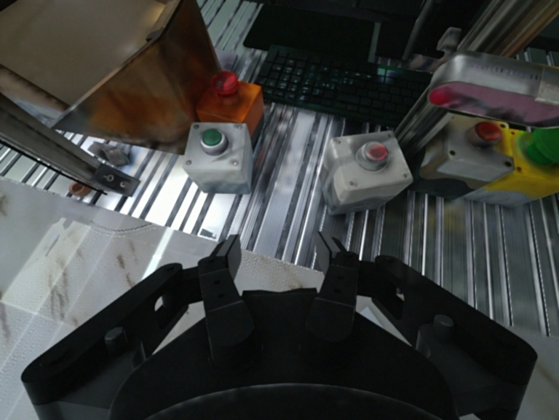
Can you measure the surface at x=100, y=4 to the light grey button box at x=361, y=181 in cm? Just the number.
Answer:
37.2
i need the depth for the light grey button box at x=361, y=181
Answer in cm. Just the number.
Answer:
21.4
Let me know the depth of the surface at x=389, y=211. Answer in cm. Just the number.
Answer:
28.9
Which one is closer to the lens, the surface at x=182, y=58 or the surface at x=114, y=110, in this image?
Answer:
surface at x=114, y=110
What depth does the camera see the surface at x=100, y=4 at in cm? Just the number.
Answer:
24.5
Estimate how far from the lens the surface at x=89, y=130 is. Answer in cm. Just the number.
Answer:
17.8
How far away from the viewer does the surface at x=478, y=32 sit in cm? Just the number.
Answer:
16.1
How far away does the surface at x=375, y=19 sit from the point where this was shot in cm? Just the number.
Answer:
87.7
